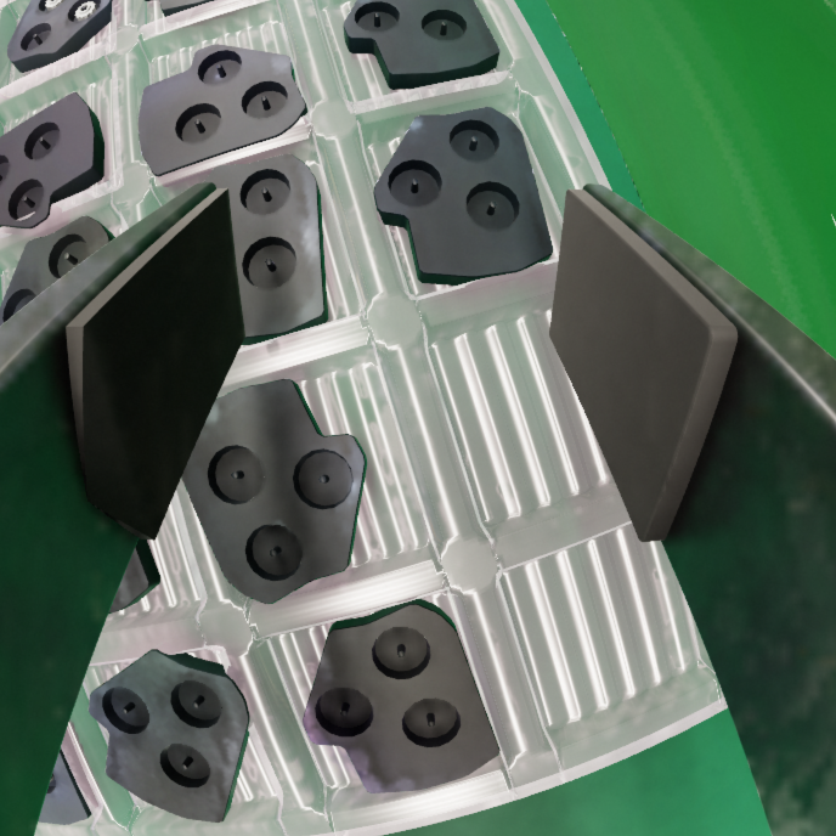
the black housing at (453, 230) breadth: 1.6 in
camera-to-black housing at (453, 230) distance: 5.3 in
